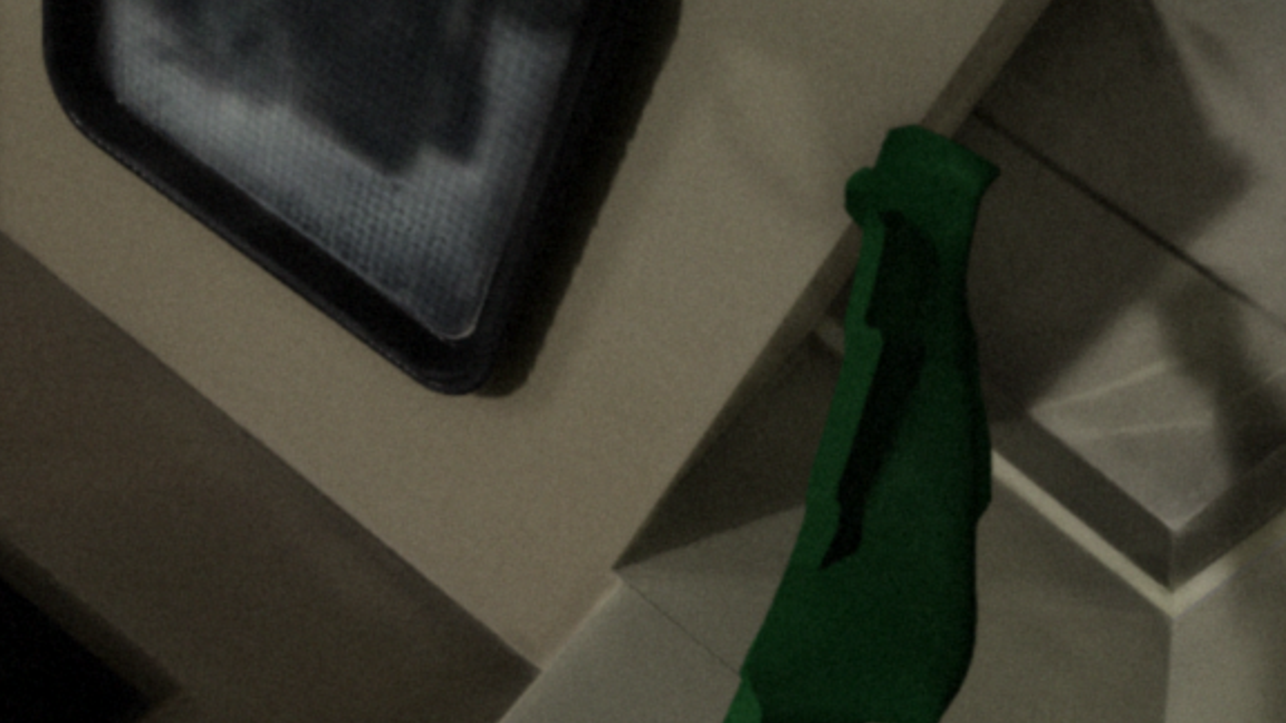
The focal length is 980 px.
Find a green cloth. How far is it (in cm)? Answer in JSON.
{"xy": [793, 710], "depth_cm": 13.7}
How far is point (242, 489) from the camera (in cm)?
49.7
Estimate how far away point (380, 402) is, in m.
0.466
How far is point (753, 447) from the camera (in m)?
0.560
